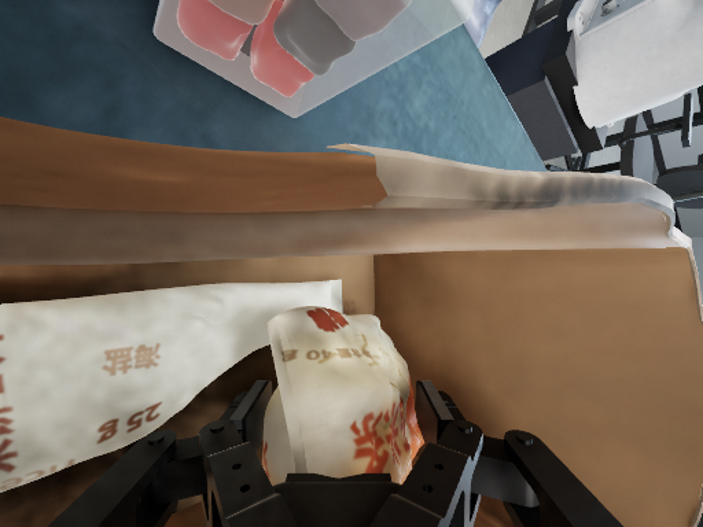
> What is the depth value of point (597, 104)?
approx. 39.7 cm
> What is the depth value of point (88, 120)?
approx. 12.8 cm
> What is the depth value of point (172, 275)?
approx. 14.2 cm
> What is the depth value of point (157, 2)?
approx. 14.2 cm
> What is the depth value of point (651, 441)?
approx. 10.1 cm
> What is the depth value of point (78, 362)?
approx. 10.5 cm
